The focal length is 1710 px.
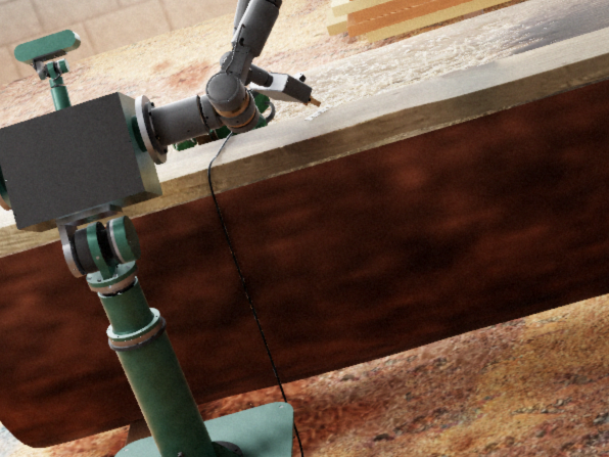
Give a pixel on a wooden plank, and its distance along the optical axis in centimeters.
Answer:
(532, 69), 421.3 centimeters

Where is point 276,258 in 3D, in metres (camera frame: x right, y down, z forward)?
(-0.072, 0.076, 4.376)

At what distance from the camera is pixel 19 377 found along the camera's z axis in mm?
4577

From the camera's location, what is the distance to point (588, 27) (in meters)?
4.512

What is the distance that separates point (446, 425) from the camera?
458.6 cm

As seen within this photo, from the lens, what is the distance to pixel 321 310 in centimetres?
447.1

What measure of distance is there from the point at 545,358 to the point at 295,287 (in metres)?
0.782

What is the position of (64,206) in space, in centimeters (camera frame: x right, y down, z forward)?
(-55.4, -5.2, 395.8)

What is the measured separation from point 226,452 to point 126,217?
0.671 m

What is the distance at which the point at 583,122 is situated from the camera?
418.6 centimetres

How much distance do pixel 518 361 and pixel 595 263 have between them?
452 mm

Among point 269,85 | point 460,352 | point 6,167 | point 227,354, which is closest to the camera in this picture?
point 6,167

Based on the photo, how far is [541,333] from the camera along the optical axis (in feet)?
15.923

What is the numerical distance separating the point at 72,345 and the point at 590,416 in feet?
4.471

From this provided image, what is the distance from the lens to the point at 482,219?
430.4 centimetres

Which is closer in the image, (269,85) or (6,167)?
(6,167)

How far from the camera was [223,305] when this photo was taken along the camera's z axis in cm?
445.4
